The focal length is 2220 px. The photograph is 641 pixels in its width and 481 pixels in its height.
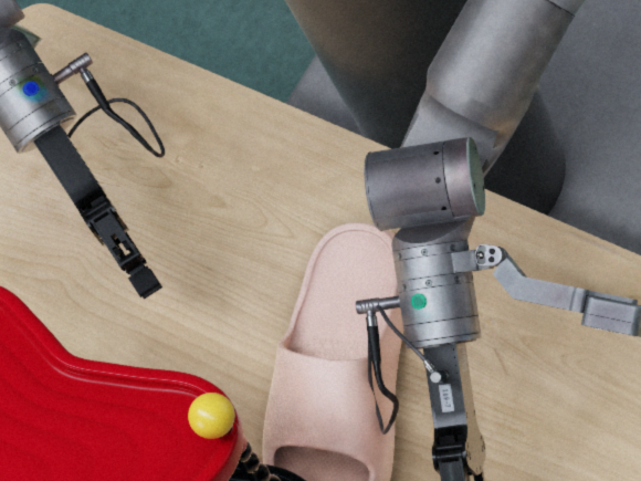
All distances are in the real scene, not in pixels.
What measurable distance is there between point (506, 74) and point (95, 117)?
0.488 metres

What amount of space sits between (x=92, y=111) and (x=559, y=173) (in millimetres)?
557

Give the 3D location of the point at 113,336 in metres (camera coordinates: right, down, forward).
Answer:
(-0.175, 0.081, 1.873)

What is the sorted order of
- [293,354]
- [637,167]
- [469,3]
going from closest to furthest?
[469,3], [293,354], [637,167]

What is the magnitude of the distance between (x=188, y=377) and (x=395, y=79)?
1.527 ft

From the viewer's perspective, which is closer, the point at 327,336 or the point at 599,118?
the point at 327,336

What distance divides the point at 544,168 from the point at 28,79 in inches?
23.27

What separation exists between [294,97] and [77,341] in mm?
537

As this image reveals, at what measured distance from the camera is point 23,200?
1949mm

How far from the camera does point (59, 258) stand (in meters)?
1.917

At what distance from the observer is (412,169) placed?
1.622m

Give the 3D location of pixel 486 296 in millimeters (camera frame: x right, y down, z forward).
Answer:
(135, 46, 1795)

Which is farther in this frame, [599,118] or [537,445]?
[599,118]

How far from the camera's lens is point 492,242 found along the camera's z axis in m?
1.813

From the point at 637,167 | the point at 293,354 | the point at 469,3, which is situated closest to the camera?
the point at 469,3

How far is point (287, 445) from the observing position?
1737mm

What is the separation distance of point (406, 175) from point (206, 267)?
30.7 centimetres

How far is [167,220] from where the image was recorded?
6.242 feet

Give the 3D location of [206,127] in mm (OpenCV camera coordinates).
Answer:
(-99, -98, 1928)

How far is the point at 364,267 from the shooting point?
1808 mm

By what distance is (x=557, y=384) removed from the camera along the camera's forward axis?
68.89 inches

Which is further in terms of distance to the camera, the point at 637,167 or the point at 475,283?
the point at 637,167

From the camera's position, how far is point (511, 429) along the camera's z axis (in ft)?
5.726
